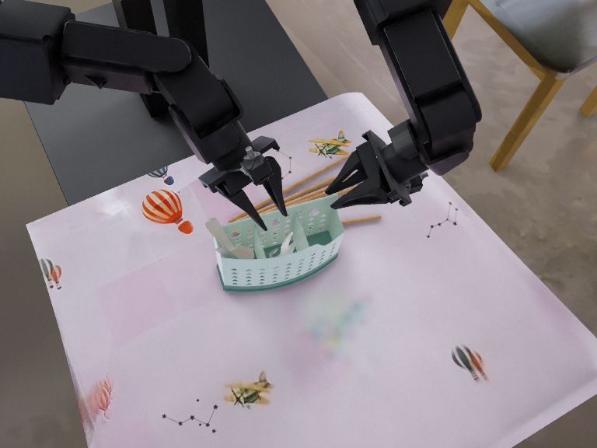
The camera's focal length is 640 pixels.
**Question:** Determine whether the spot at [162, 115] is positioned at a distance of less than 2000 mm from the camera. (yes/no)
**Answer:** yes

**Question:** What's the range from the camera to the spot at [154, 51]?
**Answer:** Approximately 753 mm.

**Question:** Compute the depth of the spot at [186, 11] in camera coordinates.
**Answer:** Approximately 1170 mm.

**Question:** So how far away from us is the spot at [440, 165] in this picture?
**Answer:** It's 839 mm away.

**Question:** Compute the norm of the vector from the spot at [154, 51] to the spot at [440, 165].
**Answer:** I get 386 mm.

